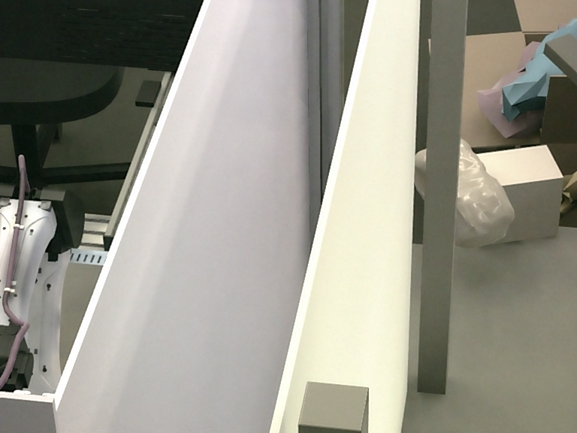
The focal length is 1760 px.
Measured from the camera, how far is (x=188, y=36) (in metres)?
2.326

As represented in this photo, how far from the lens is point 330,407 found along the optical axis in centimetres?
110.7

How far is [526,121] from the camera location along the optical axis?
3638 mm

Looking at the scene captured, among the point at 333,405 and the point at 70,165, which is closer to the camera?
the point at 333,405

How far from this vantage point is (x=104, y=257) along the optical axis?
2.712m

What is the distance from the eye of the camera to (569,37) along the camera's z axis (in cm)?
274.2

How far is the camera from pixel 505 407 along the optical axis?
7.992 feet

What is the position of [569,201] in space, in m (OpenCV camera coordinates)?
(0.549, -0.029, 3.438)

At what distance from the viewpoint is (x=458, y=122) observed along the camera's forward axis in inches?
85.32

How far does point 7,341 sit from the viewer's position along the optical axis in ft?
6.656

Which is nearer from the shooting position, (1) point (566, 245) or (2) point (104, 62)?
(2) point (104, 62)

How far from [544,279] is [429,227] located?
0.430 meters

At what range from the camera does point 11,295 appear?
206.9 cm

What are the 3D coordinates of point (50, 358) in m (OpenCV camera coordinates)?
(-0.302, 0.180, 2.233)

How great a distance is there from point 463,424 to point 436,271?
0.235m

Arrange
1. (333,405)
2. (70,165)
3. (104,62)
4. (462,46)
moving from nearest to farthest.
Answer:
(333,405), (462,46), (104,62), (70,165)

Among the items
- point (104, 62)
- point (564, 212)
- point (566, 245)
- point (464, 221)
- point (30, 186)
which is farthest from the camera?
point (30, 186)

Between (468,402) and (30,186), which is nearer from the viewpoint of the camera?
(468,402)

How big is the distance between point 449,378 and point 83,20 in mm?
715

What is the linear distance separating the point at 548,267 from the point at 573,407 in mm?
300

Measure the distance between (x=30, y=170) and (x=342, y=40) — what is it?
1861mm

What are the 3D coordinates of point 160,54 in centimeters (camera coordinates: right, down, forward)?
(-17.1, -21.7, 235.1)

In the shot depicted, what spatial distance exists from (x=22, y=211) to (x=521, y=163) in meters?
0.878
